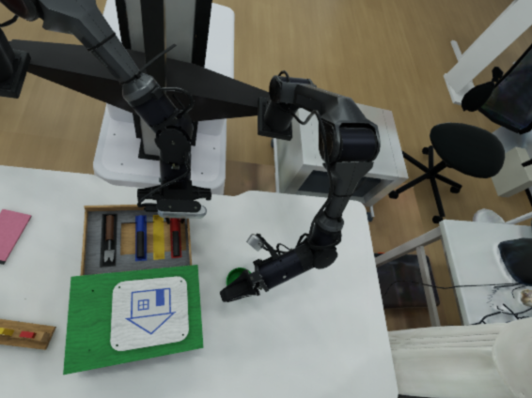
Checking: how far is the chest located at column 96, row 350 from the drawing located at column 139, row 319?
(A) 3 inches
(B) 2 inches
A
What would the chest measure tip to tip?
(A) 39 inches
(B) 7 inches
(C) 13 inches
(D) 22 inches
C
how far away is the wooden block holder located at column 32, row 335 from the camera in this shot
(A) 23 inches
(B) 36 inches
A
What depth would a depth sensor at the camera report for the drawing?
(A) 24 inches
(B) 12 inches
A
